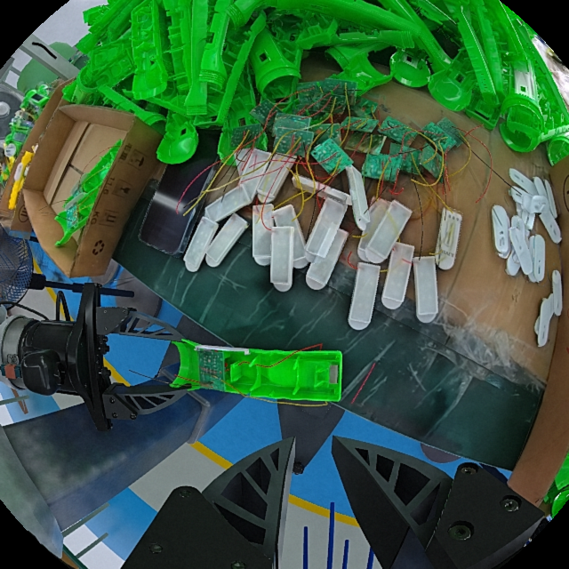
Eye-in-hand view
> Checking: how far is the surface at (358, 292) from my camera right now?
About 8.1 inches
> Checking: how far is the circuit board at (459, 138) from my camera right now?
About 7.0 inches
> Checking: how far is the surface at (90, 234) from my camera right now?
About 8.5 inches
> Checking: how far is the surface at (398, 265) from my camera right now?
About 7.8 inches
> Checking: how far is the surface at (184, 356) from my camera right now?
About 9.3 inches
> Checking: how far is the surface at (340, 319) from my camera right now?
About 8.5 inches
